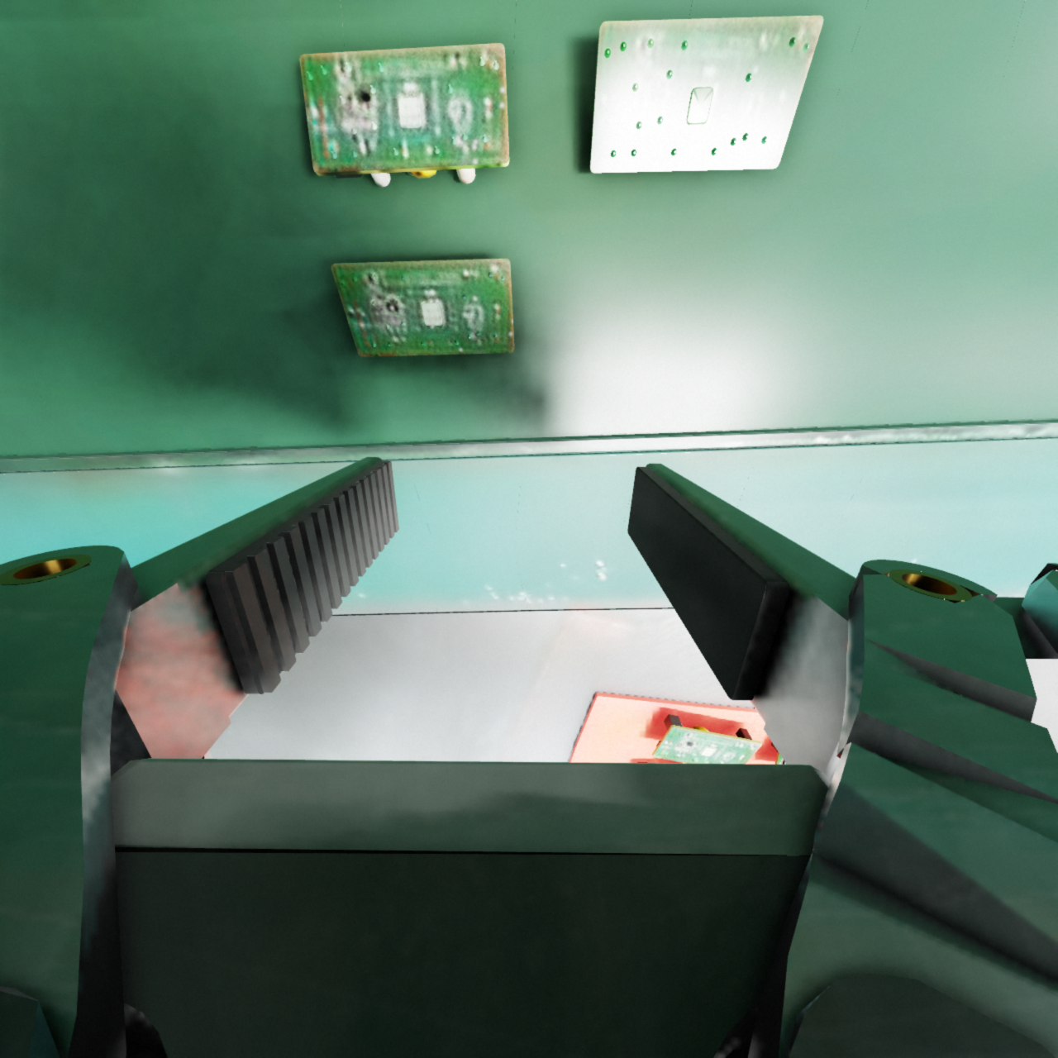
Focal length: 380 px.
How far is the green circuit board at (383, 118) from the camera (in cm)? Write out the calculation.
Actual size ≈ 5.7 cm
Edges: (307, 123), (507, 111)
Size in pixels = √((507 - 307)² + (123 - 111)²) = 200 px
Distance from the camera = focal length × actual size / size in pixels = 380 × 5.7 / 200 = 10.8 cm
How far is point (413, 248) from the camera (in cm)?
13.4
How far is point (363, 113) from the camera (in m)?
0.108
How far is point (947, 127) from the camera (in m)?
0.120
